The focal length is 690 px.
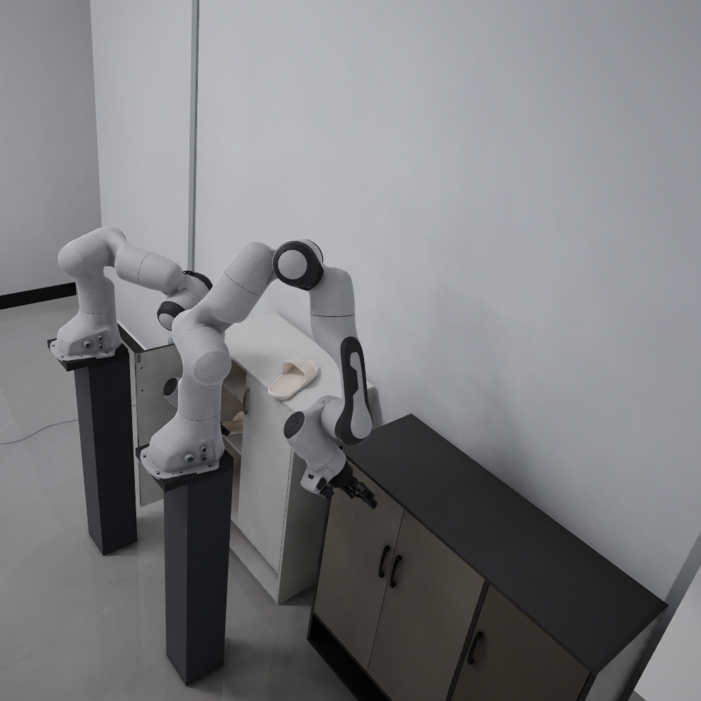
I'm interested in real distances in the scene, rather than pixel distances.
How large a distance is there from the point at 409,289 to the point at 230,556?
1368 millimetres

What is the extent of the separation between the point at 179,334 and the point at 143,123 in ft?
6.20

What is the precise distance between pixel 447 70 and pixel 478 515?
1.18 metres

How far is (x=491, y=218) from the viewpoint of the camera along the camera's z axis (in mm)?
1813

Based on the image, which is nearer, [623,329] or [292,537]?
[623,329]

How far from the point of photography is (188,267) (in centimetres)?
318.4

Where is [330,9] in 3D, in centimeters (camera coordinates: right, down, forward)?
(-6.1, -102.6, 209.3)

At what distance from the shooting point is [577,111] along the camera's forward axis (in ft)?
5.12

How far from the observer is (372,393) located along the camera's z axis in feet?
7.74

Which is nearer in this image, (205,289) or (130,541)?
(205,289)

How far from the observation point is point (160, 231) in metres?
3.35

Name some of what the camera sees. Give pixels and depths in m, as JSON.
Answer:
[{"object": "white slipper", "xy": [286, 382], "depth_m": 2.280}]

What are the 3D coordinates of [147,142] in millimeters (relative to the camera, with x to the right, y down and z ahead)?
(-946, -971, 3236)

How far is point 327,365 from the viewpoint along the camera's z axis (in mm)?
2422

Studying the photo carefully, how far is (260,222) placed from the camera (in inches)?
104.75

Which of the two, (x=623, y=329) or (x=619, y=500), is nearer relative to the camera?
(x=623, y=329)

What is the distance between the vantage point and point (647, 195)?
4.862ft

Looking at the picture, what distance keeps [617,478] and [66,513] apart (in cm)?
218.6
